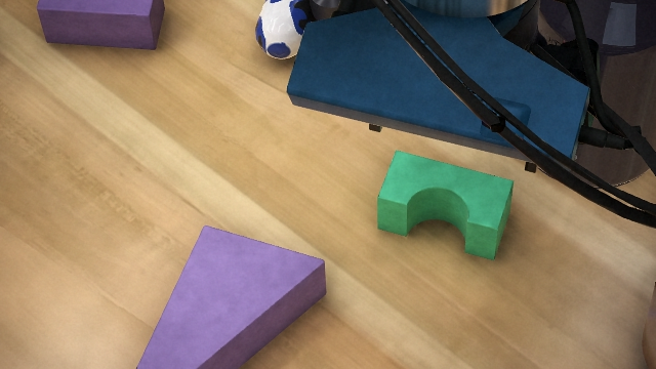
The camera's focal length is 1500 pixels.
farther of the surface at (491, 88) and the purple triangle block at (248, 286) = the purple triangle block at (248, 286)
the surface at (318, 202) to the green arch block at (477, 197) straight line = 10.4 centimeters
the green arch block at (477, 197) z distance from camera = 88.0 centimeters
the surface at (513, 181) distance from viewpoint = 88.5 centimeters
the surface at (114, 167) depth (from camera) = 94.3 centimeters
depth at the surface at (643, 297) = 88.0 centimeters
estimated depth of the surface at (617, 233) = 90.6 centimeters
